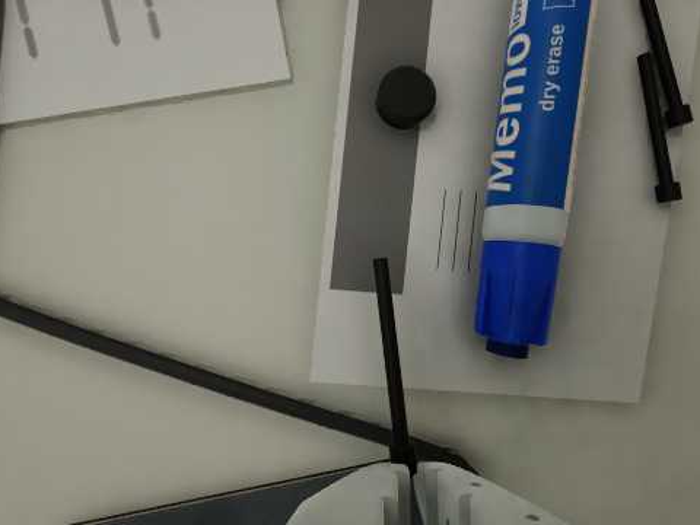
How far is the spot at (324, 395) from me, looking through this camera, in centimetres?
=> 10.5 cm.
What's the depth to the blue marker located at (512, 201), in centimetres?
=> 9.1 cm.
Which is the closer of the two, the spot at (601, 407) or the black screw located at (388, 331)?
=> The black screw located at (388, 331).
